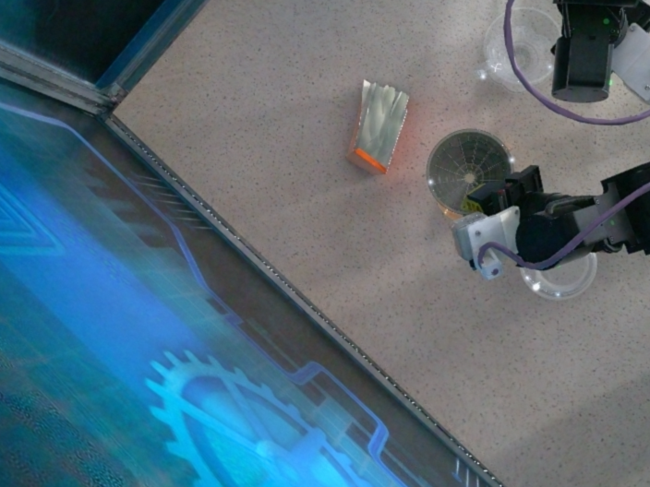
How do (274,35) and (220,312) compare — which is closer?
(220,312)

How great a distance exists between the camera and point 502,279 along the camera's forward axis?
43.15 inches

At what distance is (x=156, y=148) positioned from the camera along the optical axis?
3.915ft

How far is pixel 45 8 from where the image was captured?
3.290ft

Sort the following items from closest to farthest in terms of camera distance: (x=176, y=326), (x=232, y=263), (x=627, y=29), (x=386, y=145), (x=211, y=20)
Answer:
1. (x=176, y=326)
2. (x=627, y=29)
3. (x=386, y=145)
4. (x=232, y=263)
5. (x=211, y=20)

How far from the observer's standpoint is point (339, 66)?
3.757 ft

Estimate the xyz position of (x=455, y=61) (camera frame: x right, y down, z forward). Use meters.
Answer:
(0.191, -0.266, 1.115)

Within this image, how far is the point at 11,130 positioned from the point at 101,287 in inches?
11.25

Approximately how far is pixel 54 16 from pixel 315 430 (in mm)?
650

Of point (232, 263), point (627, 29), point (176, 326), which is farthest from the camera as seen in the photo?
point (232, 263)

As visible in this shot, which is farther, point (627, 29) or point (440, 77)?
point (440, 77)

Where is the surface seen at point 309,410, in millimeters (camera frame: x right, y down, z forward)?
(-16, 177, 816)

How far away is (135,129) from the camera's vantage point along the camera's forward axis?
47.25 inches

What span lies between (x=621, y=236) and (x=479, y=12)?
0.491m

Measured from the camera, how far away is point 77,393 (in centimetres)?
51.0

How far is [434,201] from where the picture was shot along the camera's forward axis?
1.116 metres

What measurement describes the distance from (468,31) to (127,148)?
55.0 centimetres

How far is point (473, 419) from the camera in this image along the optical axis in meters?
1.099

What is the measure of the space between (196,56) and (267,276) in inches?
13.97

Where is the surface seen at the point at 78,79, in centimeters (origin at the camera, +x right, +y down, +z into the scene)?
(-37.4, -24.9, 117.6)

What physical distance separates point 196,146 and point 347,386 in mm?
444

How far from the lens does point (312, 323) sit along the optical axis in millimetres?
1149

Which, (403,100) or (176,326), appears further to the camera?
(403,100)
